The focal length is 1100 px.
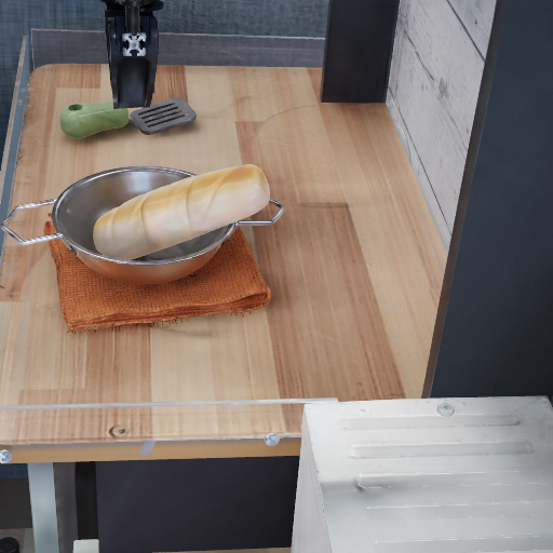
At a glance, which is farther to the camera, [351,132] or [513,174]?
[351,132]

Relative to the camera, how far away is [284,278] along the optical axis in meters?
0.59

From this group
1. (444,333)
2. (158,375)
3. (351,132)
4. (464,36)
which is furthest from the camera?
(351,132)

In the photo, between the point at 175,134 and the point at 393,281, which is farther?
the point at 175,134

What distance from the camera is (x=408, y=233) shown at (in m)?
0.63

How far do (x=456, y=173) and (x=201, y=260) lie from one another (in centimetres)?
15.2

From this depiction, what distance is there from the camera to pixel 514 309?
462mm

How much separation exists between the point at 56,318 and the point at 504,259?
0.749 feet

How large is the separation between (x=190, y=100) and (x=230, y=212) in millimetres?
221

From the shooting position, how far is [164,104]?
0.73 metres

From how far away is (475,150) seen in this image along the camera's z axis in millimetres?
417

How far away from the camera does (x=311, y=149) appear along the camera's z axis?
709 mm

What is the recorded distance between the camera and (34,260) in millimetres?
587

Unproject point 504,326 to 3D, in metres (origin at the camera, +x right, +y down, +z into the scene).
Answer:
(0.097, 0.021, 0.467)

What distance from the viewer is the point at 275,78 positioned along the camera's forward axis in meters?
0.79

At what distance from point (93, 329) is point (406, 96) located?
0.28 m

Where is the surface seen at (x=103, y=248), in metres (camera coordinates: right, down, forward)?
(-0.090, -0.014, 0.572)
